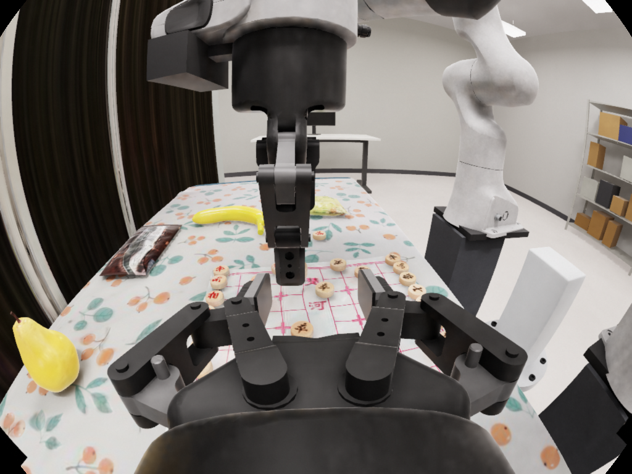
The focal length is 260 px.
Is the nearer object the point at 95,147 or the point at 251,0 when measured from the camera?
the point at 251,0

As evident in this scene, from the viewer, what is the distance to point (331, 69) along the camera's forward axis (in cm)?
12.3

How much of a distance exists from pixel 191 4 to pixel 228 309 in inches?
6.62

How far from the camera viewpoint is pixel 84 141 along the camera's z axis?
1.282 feet

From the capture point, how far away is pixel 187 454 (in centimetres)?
2.0

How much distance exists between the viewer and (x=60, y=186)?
0.317 meters

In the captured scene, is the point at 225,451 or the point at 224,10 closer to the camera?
the point at 225,451

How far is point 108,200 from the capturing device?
1.702 feet

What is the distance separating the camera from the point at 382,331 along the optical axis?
76 millimetres

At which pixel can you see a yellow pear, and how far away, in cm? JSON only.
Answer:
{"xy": [61, 360], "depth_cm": 14.4}

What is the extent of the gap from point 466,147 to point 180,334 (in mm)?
576

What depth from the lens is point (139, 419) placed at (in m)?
0.057

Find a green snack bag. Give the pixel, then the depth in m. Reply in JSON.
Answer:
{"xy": [335, 207], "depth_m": 0.572}

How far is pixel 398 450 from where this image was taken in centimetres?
2.0

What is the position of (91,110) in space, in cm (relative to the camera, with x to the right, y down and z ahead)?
(-53.9, -30.4, 39.6)

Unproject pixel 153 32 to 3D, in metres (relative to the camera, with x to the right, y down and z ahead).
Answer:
(-0.096, -0.121, 0.097)

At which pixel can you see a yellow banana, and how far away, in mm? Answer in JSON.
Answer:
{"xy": [216, 216], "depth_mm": 541}

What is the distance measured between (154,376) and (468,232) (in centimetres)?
55.8

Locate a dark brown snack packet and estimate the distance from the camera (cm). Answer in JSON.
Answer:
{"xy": [141, 244], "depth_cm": 41.2}

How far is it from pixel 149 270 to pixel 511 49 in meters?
0.773

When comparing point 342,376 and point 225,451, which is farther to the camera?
point 342,376
